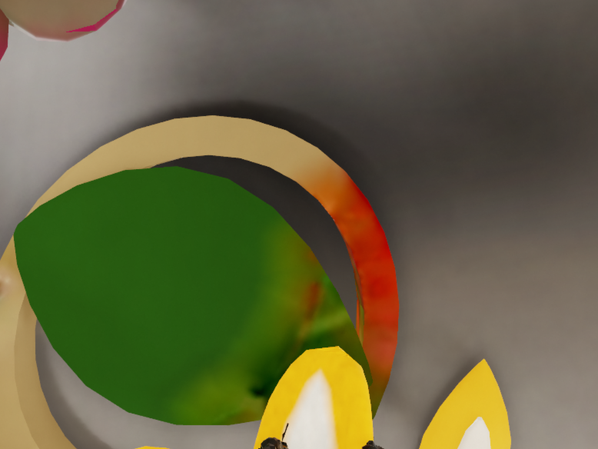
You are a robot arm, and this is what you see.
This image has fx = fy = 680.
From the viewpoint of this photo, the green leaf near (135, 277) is 13.0 centimetres away.
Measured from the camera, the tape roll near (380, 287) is 13.5 centimetres away.
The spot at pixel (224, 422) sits 13.6 centimetres from the camera.
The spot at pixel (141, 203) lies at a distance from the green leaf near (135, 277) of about 1.4 centimetres.
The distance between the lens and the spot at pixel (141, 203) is 12.8 centimetres.
